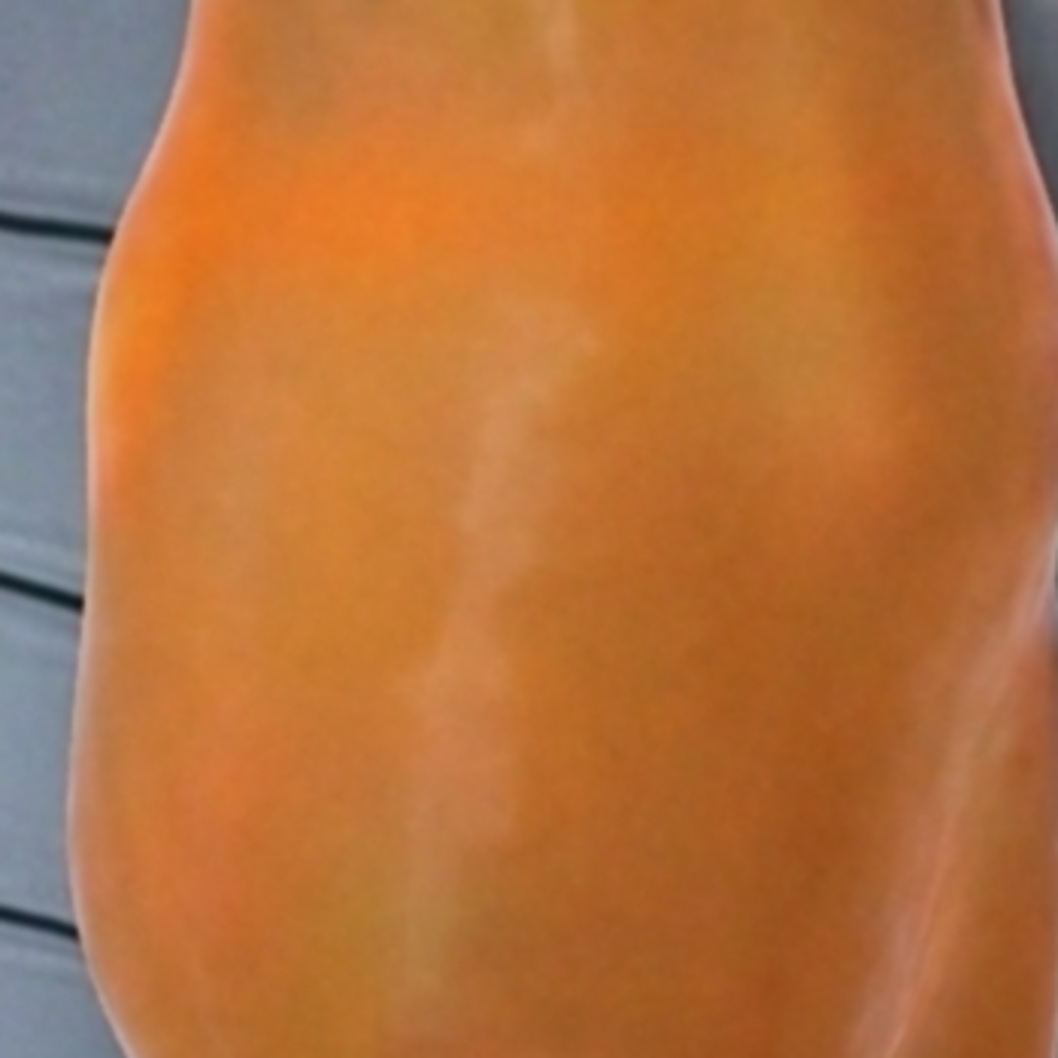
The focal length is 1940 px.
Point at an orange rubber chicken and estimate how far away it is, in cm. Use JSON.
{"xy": [483, 1007], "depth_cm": 11.3}
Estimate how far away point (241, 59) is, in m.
0.124
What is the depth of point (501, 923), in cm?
11.3
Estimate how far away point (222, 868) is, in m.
0.118
